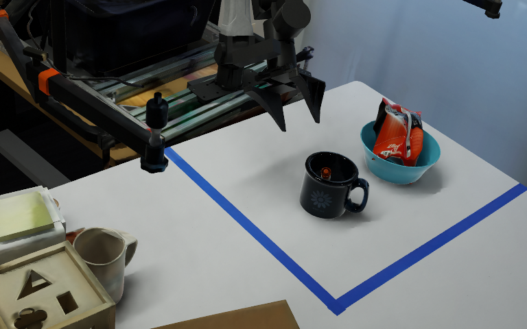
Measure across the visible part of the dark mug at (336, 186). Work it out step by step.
Physical size: about 12.8 cm
Edges: (302, 180), (369, 192)
Apparent size = sqrt((369 - 302)^2 + (192 - 180)^2) = 68 px
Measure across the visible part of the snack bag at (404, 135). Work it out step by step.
Physical size: about 10.9 cm
Edges: (374, 125), (422, 142)
Apparent size = sqrt((422 - 374)^2 + (142 - 125)^2) = 51 px
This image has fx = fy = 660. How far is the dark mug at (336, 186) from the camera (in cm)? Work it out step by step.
Depth = focal length * physical size / apparent size = 660 * 12.8 / 68 = 124.2 cm
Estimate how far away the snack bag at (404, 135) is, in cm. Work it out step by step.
Depth = focal length * physical size / apparent size = 660 * 10.9 / 51 = 141.1 cm
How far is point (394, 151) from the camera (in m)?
1.369
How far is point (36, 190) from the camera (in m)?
1.014
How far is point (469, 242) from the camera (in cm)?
128.7
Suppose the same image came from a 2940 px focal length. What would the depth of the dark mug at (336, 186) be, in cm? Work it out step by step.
Depth = focal length * physical size / apparent size = 2940 * 12.8 / 68 = 553.4 cm
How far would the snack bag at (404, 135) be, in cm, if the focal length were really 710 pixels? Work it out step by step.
Depth = focal length * physical size / apparent size = 710 * 10.9 / 51 = 151.7 cm
